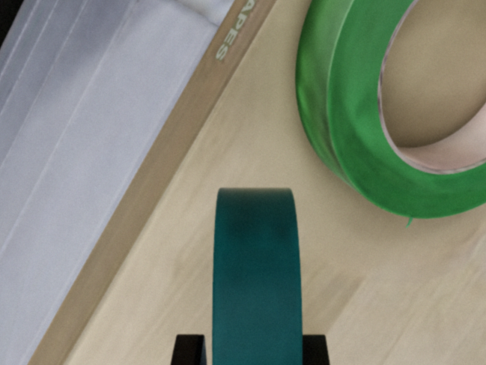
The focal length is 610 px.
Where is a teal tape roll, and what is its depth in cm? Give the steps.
Position in the image: (260, 217)
Edges: (212, 323), (302, 323)
Span in the image = 302 - 212 = 90 px
Actual span ≈ 2.0 cm
Depth = focal length · actual span / span in the image = 610 · 2.0 / 90 = 13.6 cm
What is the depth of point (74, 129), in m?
0.38
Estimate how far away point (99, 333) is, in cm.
24.2
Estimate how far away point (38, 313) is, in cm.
29.9
